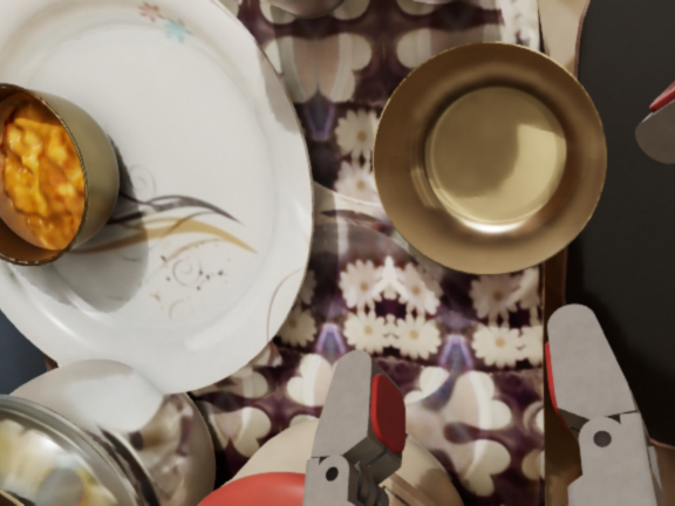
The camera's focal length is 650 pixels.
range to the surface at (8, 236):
48.8 cm
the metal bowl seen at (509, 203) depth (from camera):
38.3 cm
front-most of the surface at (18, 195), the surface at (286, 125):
the surface at (286, 125)
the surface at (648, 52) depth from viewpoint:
49.3 cm
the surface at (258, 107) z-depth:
40.8 cm
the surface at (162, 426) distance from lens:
45.3 cm
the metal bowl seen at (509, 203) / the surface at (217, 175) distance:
19.7 cm
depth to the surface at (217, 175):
44.8 cm
